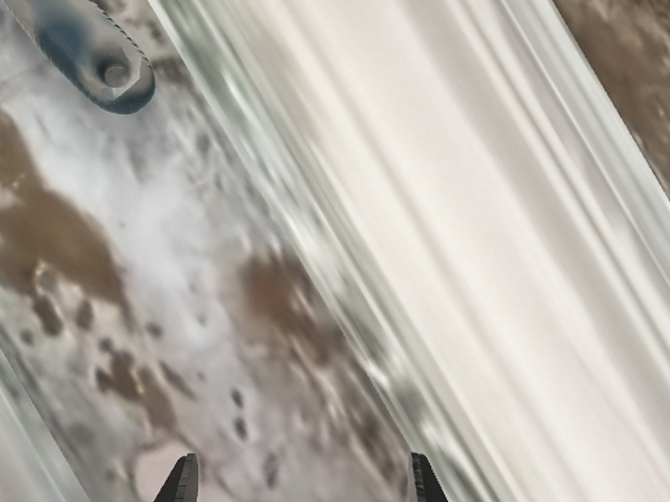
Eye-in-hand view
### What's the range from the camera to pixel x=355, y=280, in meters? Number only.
0.272

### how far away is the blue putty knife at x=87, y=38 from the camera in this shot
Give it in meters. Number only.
0.269

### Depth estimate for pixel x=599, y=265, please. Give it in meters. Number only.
0.276

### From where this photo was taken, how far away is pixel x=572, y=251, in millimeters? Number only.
274

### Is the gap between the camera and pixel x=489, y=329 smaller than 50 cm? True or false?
true

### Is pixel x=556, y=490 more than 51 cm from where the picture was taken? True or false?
false

